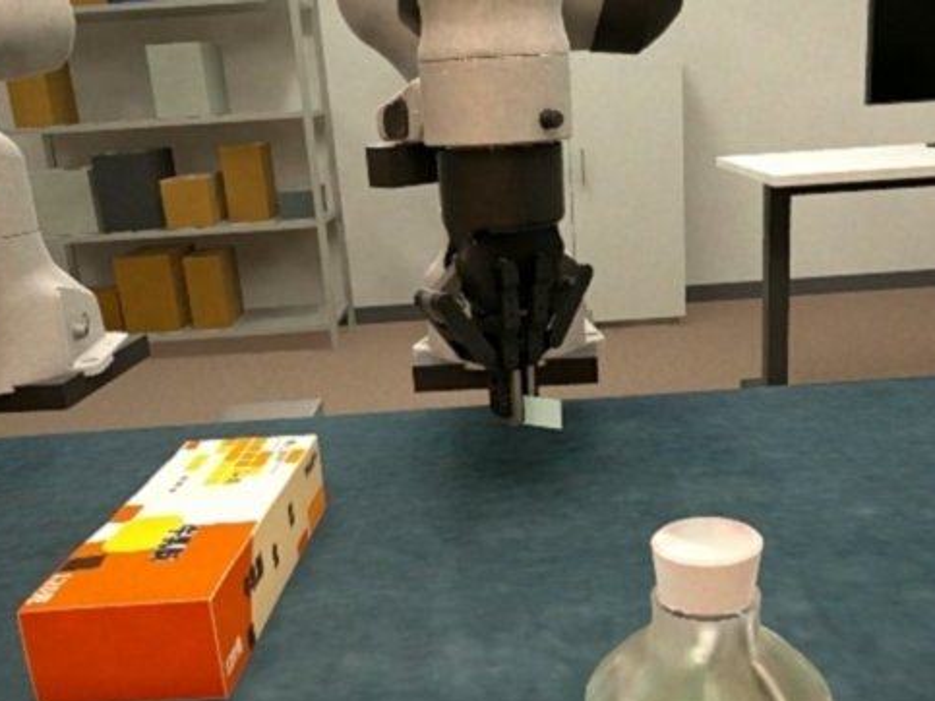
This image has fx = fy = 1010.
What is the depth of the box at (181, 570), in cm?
56.0
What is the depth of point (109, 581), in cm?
47.5
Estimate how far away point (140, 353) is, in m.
1.118
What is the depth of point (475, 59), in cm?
54.6
